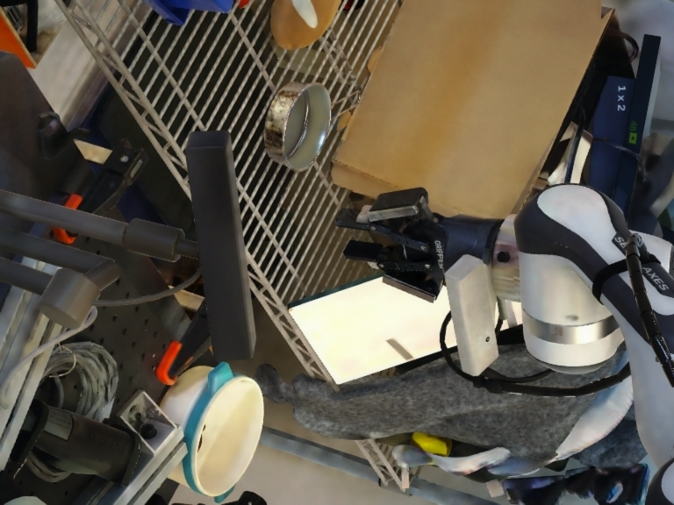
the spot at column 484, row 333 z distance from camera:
6.6 feet
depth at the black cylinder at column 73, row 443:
5.9 feet
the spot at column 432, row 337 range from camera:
7.8 feet
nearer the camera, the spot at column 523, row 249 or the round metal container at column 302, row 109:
the spot at column 523, row 249
